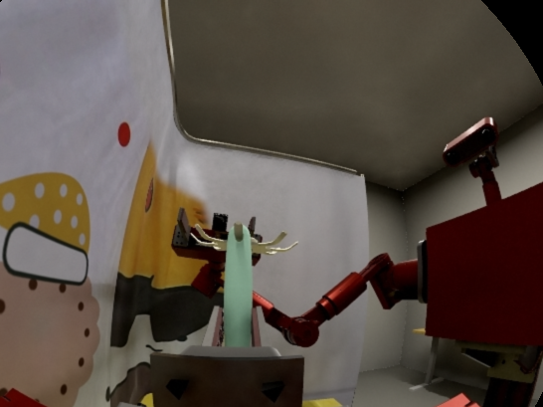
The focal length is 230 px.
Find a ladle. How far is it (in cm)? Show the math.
Location: (240, 295)
Endpoints: (223, 286), (252, 286)
Span in the image = 252 − 223 = 29 px
Actual span ≈ 2.0 cm
Distance from the camera = focal length × actual span / span in the image = 230 × 2.0 / 29 = 15.9 cm
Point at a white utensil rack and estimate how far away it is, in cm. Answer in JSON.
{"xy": [254, 245], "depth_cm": 20.0}
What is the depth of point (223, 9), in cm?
106.8
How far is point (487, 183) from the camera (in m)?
0.260
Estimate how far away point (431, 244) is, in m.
0.370
